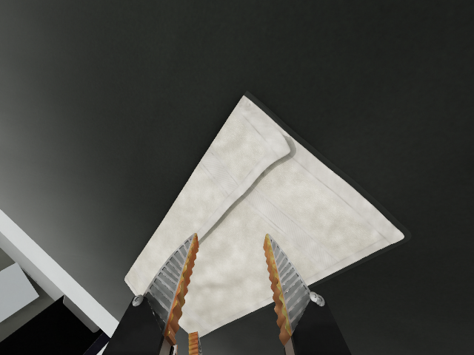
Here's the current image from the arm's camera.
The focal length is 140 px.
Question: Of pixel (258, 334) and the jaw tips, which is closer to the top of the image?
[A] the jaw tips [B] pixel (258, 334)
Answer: [A]

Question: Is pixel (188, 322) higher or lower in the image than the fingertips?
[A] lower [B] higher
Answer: [A]

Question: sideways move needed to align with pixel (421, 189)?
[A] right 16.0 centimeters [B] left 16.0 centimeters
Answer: [A]

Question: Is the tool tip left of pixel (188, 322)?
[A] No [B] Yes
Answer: [A]

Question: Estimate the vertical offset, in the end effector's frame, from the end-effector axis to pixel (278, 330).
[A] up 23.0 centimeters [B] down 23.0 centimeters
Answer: [B]

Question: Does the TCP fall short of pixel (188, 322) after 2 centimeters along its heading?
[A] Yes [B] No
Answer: [A]

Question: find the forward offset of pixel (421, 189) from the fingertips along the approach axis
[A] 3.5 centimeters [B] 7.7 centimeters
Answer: [A]

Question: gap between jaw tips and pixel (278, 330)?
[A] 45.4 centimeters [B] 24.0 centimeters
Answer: [B]

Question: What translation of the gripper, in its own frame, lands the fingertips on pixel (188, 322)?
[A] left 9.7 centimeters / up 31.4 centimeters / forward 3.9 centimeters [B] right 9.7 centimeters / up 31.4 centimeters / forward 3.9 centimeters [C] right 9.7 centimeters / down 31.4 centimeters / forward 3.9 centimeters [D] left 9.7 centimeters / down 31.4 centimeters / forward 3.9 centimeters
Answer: [D]

